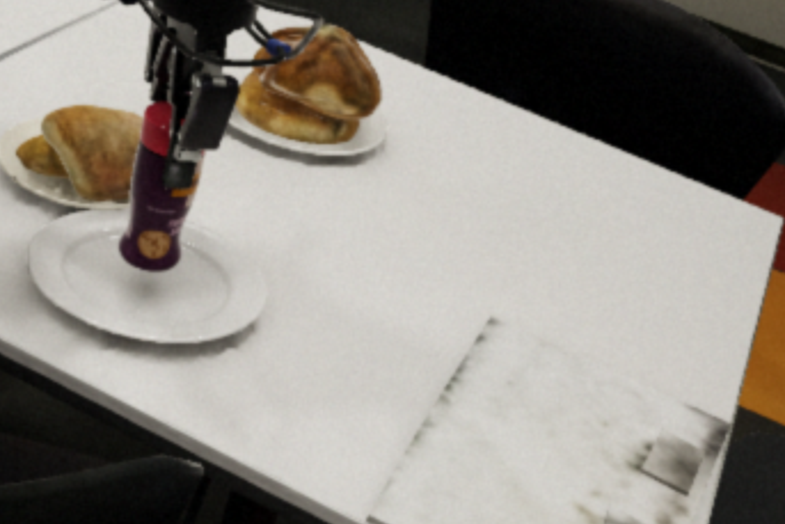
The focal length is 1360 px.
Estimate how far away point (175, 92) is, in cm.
93.8
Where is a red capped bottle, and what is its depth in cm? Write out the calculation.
Pixel: (154, 229)
Endpoints: (131, 203), (187, 215)
Size in pixels = √((187 − 131)² + (215 − 203)²) = 57 px
Physical size ≈ 4.3 cm
Distance from the camera = focal length × physical size ÷ size in pixels = 1360 × 4.3 ÷ 57 = 102.6 cm
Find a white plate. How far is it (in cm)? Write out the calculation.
Pixel: (200, 284)
Endpoints: (25, 252), (265, 300)
Size in pixels = √((265 − 25)² + (300 − 252)²) = 245 px
Physical size ≈ 18.9 cm
Distance from the camera = focal length × physical size ÷ size in pixels = 1360 × 18.9 ÷ 245 = 104.9 cm
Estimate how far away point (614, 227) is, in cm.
132.5
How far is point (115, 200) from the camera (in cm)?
114.0
